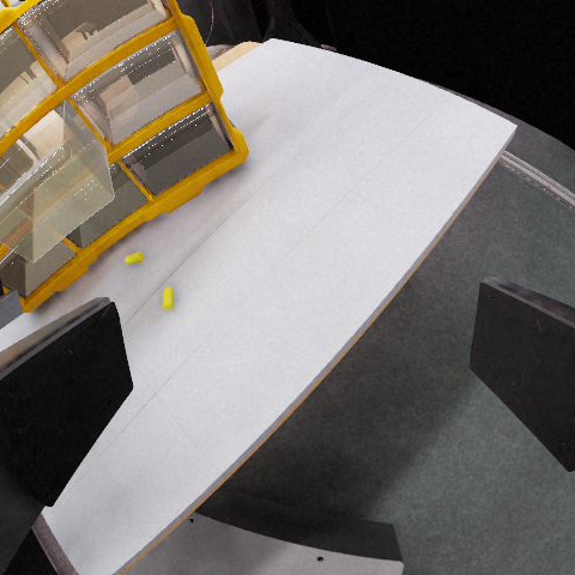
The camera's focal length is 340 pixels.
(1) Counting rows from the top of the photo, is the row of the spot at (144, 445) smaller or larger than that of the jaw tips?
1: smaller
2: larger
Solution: 2
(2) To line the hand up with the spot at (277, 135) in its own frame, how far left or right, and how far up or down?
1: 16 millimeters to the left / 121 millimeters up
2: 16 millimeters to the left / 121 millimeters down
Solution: 1
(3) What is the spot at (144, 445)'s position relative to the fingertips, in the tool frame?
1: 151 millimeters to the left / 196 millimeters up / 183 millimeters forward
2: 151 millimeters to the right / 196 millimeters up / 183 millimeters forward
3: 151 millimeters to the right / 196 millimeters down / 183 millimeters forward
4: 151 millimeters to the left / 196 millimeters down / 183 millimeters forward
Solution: 4
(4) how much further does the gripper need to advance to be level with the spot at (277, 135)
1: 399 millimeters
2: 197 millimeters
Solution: 1
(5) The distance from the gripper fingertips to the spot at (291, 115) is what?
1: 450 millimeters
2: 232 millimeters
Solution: 1
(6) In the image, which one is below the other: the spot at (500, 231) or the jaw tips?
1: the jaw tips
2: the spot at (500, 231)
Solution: 1
